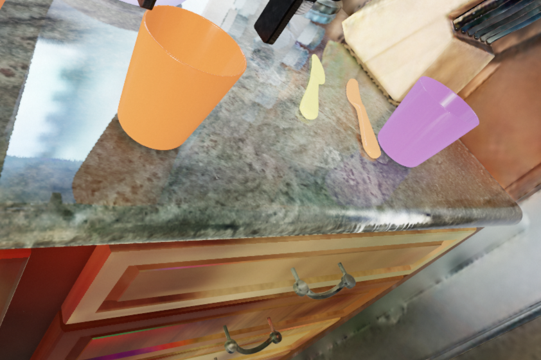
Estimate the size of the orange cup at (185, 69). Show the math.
Real span ≈ 10.3 cm
Endpoints: (162, 150), (202, 16)
Apparent span = √((202 − 162)² + (150 − 16)²) = 140 px
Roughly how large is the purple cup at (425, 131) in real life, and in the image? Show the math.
Real span ≈ 10.5 cm
Endpoints: (400, 164), (455, 93)
Apparent span = √((455 − 400)² + (164 − 93)²) = 90 px
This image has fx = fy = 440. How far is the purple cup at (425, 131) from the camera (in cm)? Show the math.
Distance from the camera = focal length × real span / apparent span = 440 × 10.5 / 90 = 51.3 cm
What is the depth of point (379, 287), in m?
0.71
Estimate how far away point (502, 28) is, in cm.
58.6
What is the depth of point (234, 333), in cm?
65.2
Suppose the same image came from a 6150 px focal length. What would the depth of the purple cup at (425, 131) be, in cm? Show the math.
Distance from the camera = focal length × real span / apparent span = 6150 × 10.5 / 90 = 717.5 cm
